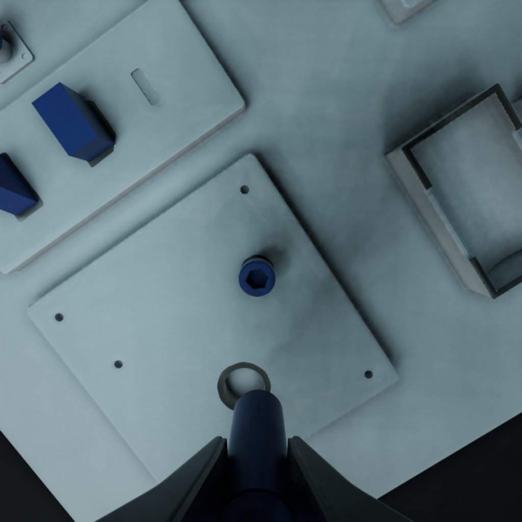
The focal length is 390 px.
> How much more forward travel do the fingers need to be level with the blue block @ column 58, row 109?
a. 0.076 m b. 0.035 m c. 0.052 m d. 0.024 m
a
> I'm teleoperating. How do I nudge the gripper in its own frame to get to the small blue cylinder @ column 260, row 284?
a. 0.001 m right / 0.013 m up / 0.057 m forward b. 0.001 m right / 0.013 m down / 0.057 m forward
a
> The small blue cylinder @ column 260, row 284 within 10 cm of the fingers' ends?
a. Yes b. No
a
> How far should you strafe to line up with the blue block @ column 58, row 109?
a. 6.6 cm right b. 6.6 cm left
b
